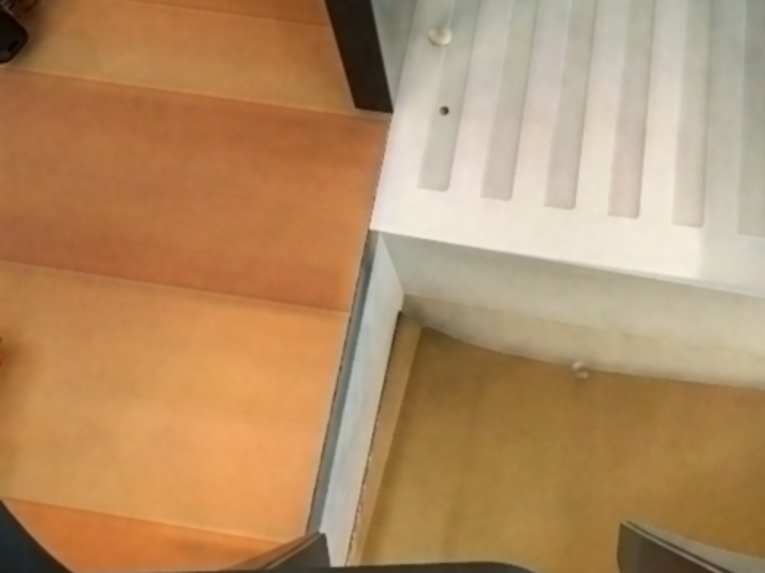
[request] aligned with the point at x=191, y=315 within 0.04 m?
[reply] Nope
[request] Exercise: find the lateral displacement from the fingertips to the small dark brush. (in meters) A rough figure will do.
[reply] 0.14 left
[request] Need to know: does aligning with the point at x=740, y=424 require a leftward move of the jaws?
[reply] Nope
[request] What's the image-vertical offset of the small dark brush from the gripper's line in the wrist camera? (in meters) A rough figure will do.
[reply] 0.08 up
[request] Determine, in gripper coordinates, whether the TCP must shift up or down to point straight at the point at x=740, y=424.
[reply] down
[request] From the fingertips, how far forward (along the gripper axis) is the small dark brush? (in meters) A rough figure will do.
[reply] 0.12
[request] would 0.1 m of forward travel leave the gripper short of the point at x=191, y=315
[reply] Nope
